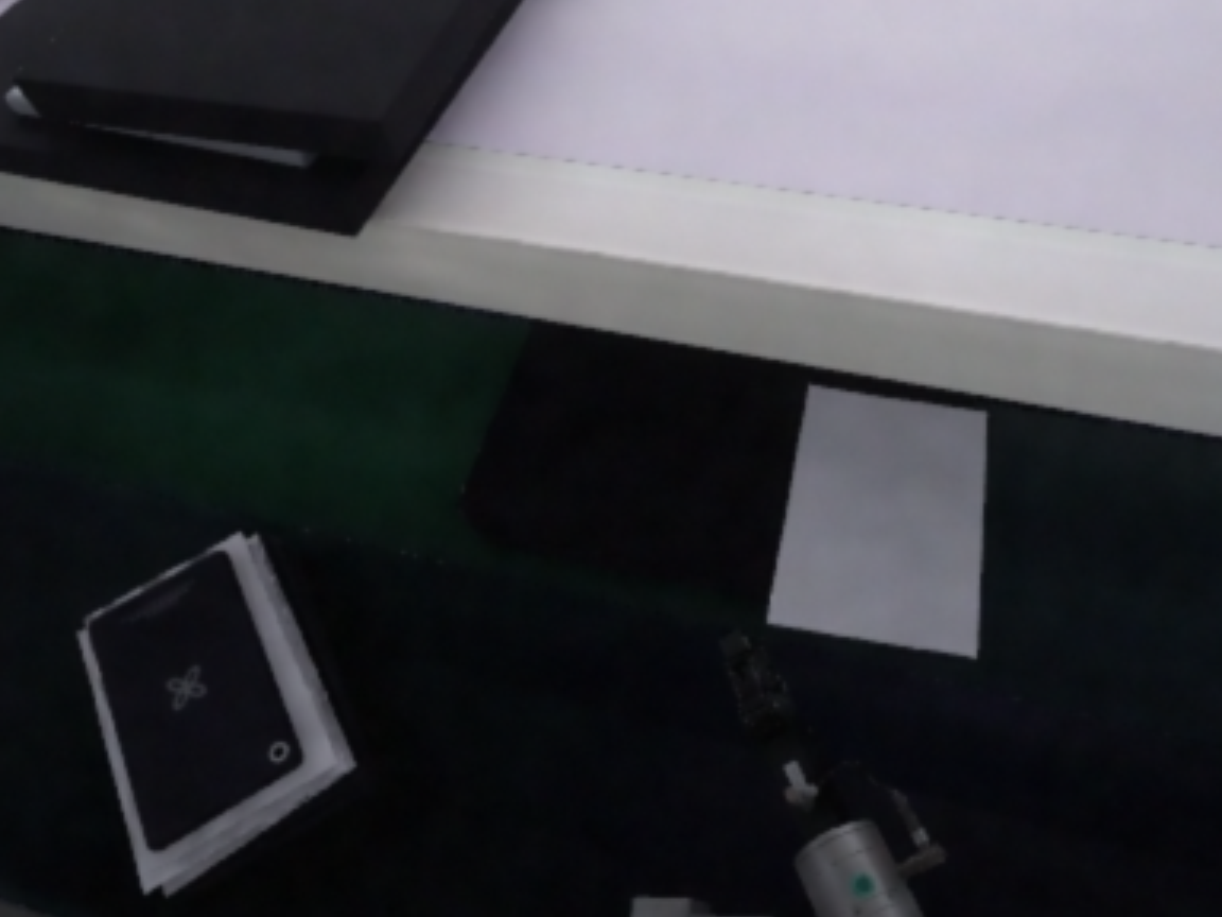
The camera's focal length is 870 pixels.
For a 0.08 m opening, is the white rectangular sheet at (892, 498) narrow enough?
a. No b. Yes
a. No

